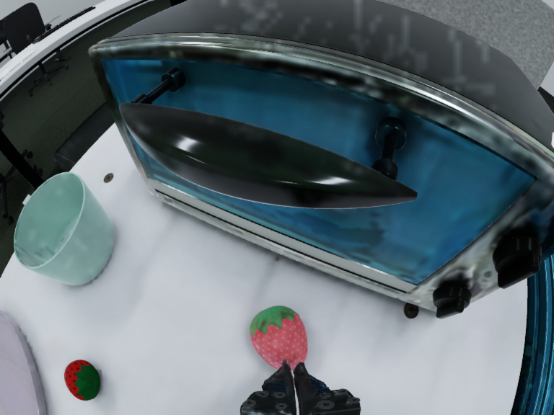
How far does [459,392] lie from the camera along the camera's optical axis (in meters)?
0.171

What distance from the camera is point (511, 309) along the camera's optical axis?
0.700ft

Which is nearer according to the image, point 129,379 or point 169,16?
point 169,16

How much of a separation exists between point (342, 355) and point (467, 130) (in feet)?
0.715

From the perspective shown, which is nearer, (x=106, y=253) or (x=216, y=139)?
(x=216, y=139)

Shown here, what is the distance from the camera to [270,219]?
20.5 centimetres

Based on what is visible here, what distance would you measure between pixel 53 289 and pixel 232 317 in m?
0.254

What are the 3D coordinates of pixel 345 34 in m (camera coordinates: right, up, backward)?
(0.038, 0.097, -0.116)

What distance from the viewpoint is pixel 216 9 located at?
0.154m

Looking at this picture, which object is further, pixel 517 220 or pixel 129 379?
pixel 129 379

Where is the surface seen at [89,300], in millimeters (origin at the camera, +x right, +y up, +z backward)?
(-224, -112, -229)

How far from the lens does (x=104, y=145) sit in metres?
0.367

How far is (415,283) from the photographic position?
0.187 meters

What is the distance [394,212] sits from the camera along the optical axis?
0.138 m

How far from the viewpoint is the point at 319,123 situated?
0.116 m

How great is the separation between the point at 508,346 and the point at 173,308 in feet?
1.350

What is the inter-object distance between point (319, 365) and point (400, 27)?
29.9 centimetres
